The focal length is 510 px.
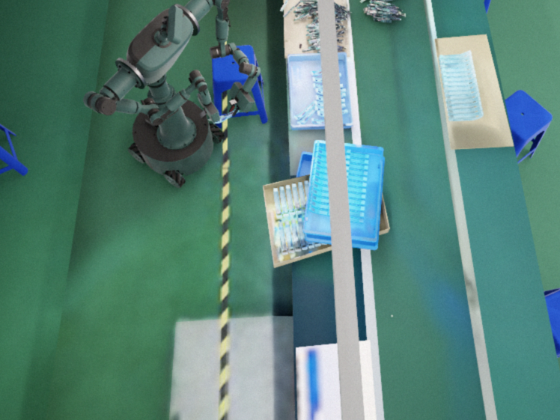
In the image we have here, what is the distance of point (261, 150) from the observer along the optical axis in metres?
3.473

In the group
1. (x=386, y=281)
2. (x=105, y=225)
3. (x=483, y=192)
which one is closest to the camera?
(x=386, y=281)

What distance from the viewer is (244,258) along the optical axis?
10.428 ft

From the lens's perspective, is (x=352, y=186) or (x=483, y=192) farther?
(x=483, y=192)

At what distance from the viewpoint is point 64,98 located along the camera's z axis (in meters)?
3.672

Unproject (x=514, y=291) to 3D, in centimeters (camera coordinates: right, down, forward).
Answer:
(103.8, 36.1, 225.0)

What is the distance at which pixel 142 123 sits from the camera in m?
3.251

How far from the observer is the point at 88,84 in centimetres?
371.5

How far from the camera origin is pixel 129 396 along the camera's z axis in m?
2.882

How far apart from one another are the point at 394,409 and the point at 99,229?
7.020 feet

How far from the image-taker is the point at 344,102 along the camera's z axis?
263.7 centimetres

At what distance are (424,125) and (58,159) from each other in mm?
2424

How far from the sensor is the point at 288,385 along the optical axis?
288.5cm

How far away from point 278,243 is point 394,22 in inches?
58.40

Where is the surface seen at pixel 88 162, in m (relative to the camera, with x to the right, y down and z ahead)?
(-1.304, -0.322, 3.465)

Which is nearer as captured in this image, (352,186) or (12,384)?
(352,186)

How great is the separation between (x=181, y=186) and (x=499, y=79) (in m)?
1.973
